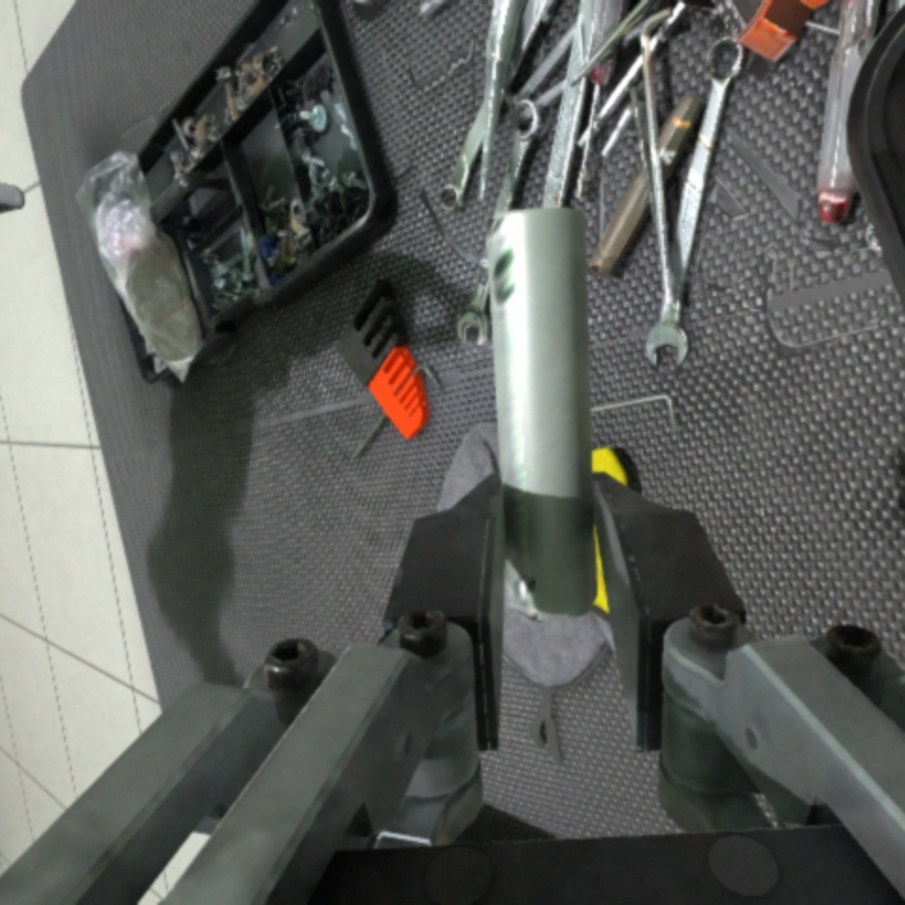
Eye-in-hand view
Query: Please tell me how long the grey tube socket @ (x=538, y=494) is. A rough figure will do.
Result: About 3 inches.
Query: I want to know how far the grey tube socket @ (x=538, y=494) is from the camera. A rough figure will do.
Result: Around 5 inches.
